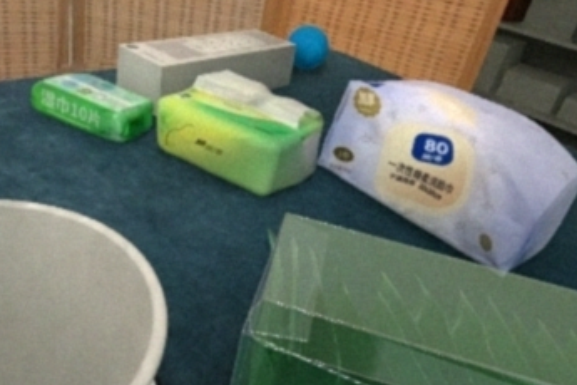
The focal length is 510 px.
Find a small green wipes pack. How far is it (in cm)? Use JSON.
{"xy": [104, 111], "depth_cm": 50.4}
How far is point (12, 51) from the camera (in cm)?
118.1
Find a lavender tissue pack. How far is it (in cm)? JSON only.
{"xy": [477, 146], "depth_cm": 41.8}
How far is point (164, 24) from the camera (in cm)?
126.2
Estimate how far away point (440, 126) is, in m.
0.438
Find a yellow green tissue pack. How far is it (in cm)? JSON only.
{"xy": [194, 123], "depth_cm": 47.4}
